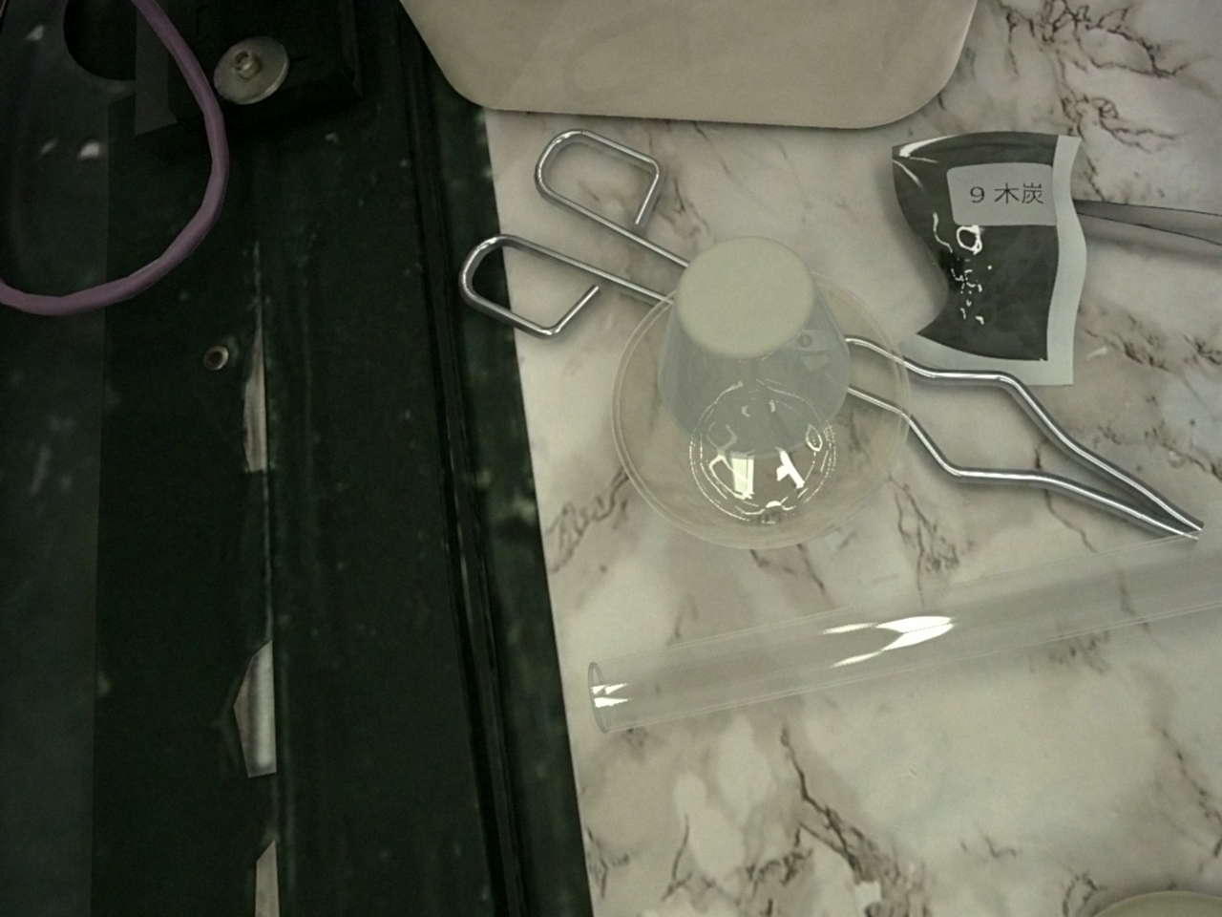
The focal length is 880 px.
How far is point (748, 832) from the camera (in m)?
0.237
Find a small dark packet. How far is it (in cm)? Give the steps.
Pixel: (998, 274)
Edge pixels: (931, 260), (1086, 256)
Span in the image = √((1086 − 931)² + (260 − 256)²) = 155 px
True span ≈ 4.4 cm
Depth = focal length × true span ÷ span in the image = 880 × 4.4 ÷ 155 = 25.0 cm
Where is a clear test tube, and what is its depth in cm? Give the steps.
Pixel: (838, 635)
Edge pixels: (902, 595), (918, 668)
Span in the image = √((918 − 902)² + (668 − 595)²) = 75 px
True span ≈ 1.9 cm
Depth = focal length × true span ÷ span in the image = 880 × 1.9 ÷ 75 = 22.3 cm
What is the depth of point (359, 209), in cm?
32.6
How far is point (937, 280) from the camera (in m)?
0.275
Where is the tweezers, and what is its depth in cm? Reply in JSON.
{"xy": [1111, 219], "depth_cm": 26.1}
